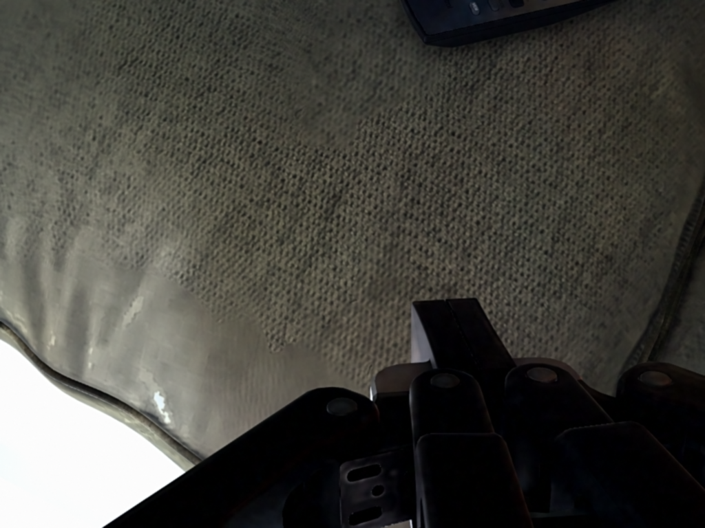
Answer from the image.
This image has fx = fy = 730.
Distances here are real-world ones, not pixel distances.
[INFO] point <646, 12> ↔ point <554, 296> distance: 15.5 cm
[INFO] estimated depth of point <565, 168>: 33.8 cm
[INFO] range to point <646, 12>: 36.5 cm
